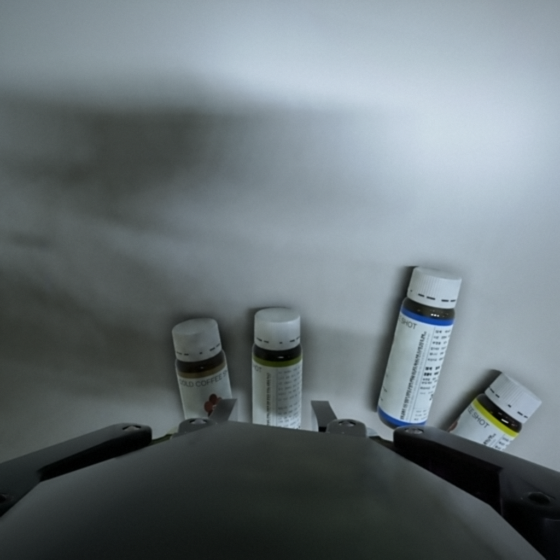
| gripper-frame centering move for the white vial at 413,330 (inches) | right by 2.5, up by 1.4 |
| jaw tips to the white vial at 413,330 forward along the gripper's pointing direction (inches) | 0.8 |
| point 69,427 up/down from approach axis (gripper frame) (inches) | down by 0.7 |
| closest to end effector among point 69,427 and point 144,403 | point 144,403 |
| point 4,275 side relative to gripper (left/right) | left |
